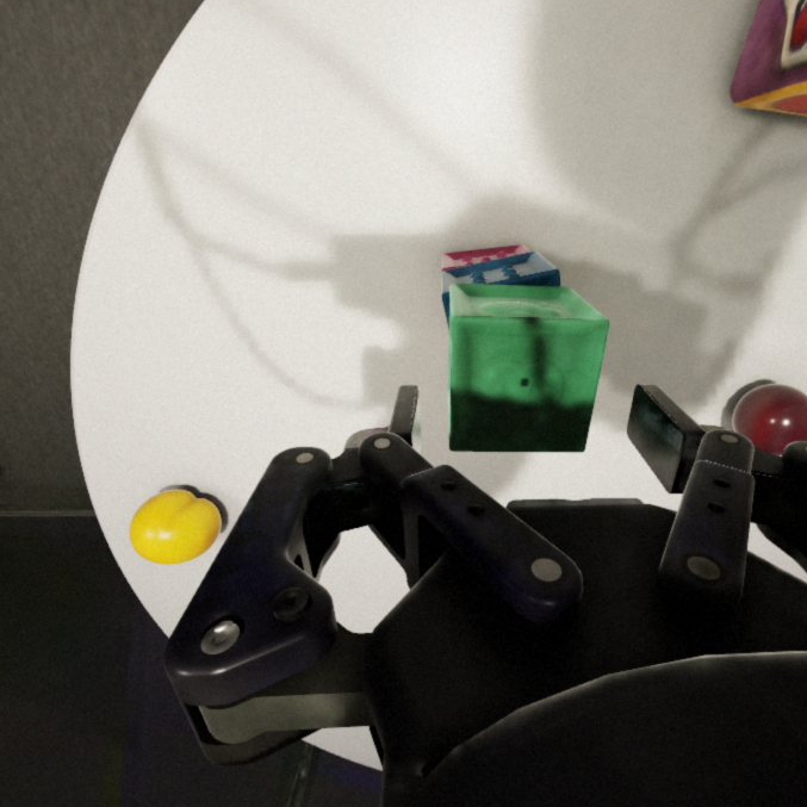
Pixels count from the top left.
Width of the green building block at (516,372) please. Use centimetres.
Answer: About 5.4 cm
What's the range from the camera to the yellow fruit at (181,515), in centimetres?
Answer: About 34.3 cm
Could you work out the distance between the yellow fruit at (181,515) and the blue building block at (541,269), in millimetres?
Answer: About 321 mm
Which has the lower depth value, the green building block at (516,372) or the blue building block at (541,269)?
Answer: The green building block
